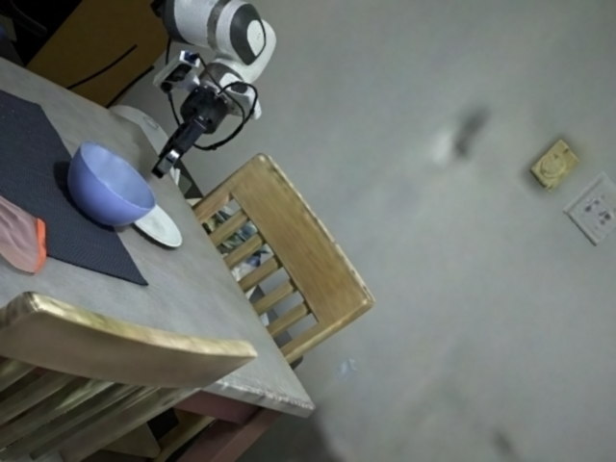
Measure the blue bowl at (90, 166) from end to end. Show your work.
Physical size ≈ 13.6 cm
Edges: (74, 156), (137, 219)
Apparent size = √((137 − 74)² + (219 − 156)²) = 89 px
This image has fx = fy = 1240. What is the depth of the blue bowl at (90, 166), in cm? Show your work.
Distance = focal length × physical size / apparent size = 1240 × 13.6 / 89 = 189.5 cm
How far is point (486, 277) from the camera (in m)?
2.87
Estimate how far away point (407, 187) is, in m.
3.08
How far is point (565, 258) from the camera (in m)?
2.76
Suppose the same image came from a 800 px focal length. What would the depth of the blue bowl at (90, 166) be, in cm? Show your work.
Distance = focal length × physical size / apparent size = 800 × 13.6 / 89 = 122.2 cm
